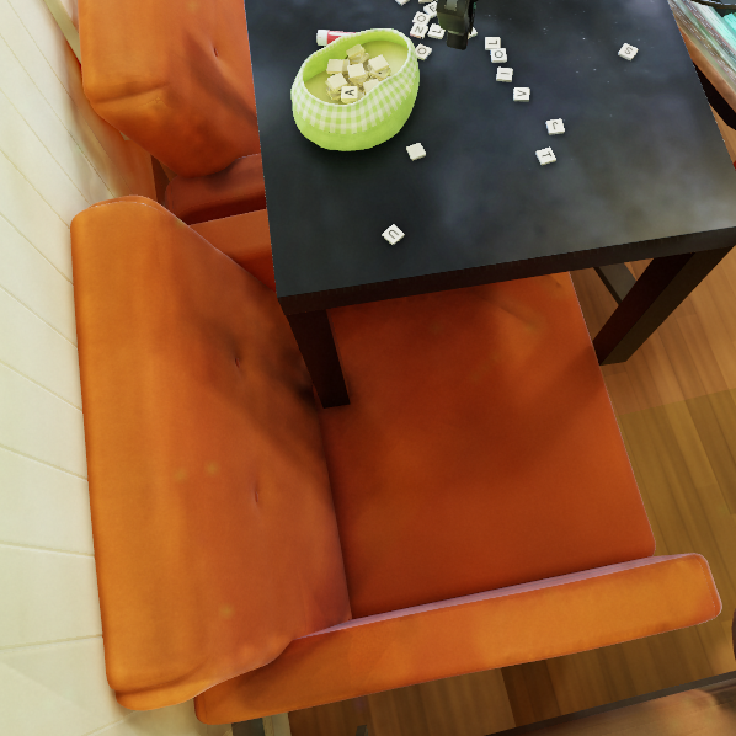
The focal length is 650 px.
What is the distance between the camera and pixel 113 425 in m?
0.733

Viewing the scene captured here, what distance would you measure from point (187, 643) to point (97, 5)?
34.12 inches

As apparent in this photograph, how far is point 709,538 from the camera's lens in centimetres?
148.7

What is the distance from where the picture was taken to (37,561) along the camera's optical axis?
577mm

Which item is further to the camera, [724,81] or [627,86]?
[724,81]

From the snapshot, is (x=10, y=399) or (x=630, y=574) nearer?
(x=10, y=399)

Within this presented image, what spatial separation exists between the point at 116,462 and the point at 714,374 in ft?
4.754

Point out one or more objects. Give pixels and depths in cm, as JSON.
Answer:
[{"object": "green container", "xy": [315, 111], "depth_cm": 74.6}]

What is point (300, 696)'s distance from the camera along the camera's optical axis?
826 millimetres

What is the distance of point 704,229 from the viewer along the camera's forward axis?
0.736m

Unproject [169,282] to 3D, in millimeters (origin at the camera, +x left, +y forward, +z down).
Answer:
(248, 821, -107)

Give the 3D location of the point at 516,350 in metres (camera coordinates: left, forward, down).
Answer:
(-0.267, 1.174, -0.032)

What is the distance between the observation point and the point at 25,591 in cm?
54.7

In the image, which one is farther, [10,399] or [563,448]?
[563,448]

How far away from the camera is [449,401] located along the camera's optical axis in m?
1.148

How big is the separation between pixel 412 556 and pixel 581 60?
767 mm

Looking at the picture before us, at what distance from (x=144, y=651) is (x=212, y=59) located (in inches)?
35.47

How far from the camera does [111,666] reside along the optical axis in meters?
0.655
